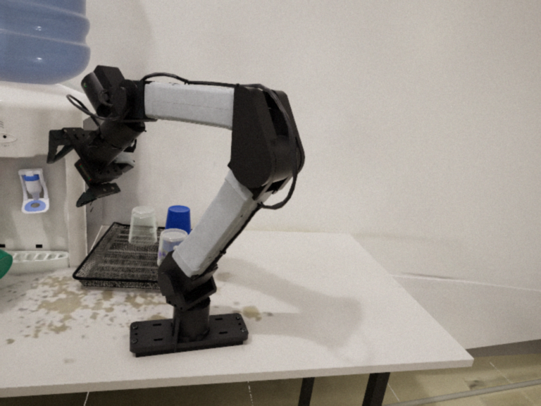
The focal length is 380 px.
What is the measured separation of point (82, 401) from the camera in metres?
1.360

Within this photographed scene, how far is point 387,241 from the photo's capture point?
4.332 ft

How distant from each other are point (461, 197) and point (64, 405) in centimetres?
158.0

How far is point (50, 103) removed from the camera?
730 millimetres

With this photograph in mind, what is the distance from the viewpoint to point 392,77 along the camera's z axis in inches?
44.65

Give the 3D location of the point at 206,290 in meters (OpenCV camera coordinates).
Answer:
(-0.111, 0.152, 0.658)

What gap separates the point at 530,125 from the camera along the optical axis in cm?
128.9

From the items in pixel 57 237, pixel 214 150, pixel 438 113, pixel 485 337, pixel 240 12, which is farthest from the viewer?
pixel 485 337

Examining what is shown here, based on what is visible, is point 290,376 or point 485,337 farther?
point 485,337

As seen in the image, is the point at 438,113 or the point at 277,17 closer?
the point at 277,17

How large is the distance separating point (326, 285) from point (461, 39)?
851 mm

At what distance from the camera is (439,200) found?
1.311 metres

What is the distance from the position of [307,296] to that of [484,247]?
3.013 ft

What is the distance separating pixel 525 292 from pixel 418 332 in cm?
106.4

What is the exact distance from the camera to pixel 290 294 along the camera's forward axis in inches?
33.54

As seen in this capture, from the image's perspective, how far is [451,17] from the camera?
3.652 feet

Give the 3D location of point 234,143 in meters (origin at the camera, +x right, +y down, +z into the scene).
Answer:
(-0.046, -0.076, 0.481)
